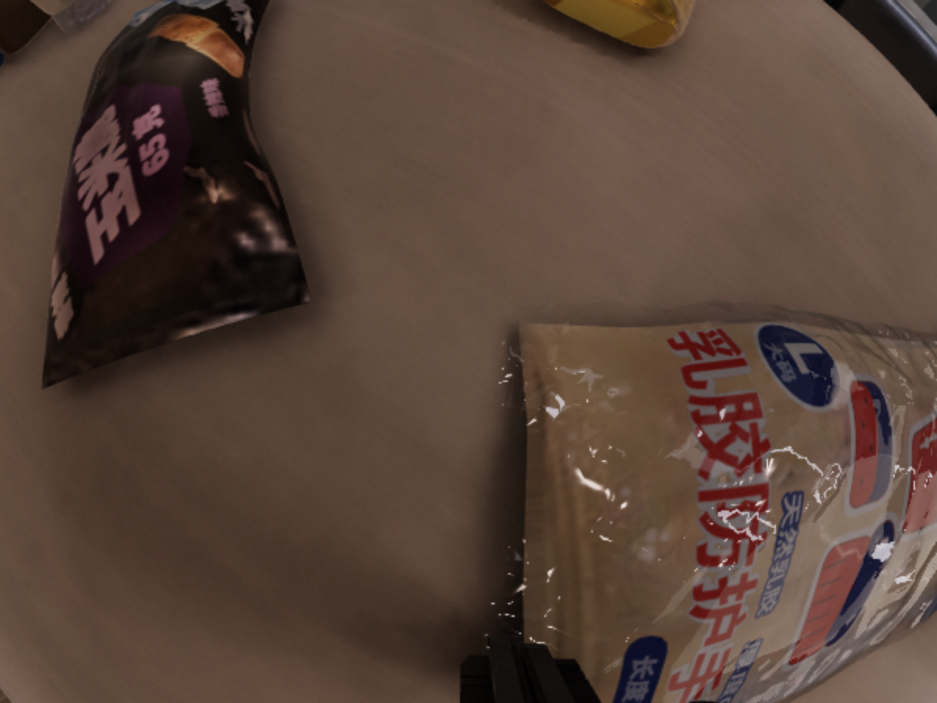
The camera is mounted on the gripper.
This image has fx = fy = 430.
Fingertips: closer than 20 centimetres to pixel (x=409, y=306)?
A: Yes
B: No

A

What's the remaining forward stroke to pixel (x=304, y=403)?

1.4 centimetres

Relative to the hand, does pixel (x=304, y=403) fall on the left or right?
A: left
B: right

A

does pixel (x=121, y=547) fall within 30 centimetres of gripper tips
A: Yes
B: No

A

